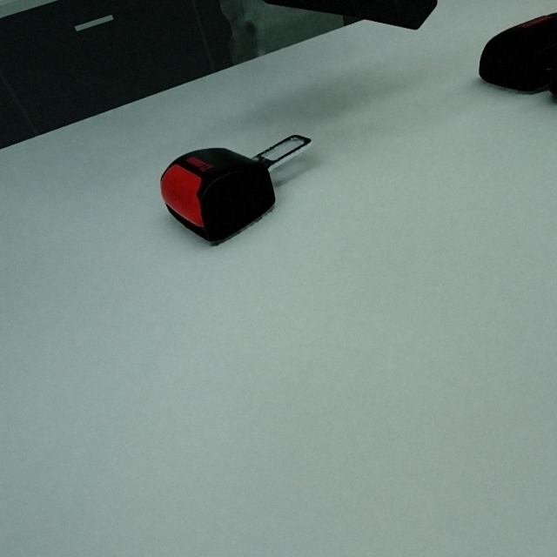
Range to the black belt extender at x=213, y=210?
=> approximately 20.5 centimeters
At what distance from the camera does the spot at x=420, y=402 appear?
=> approximately 13.0 centimeters
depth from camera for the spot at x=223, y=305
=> approximately 18.2 centimeters
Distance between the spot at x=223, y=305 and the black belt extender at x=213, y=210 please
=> approximately 5.0 centimeters
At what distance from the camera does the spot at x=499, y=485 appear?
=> approximately 10.9 centimeters
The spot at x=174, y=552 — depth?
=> approximately 11.4 centimeters
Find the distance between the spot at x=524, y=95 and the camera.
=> approximately 26.4 centimeters
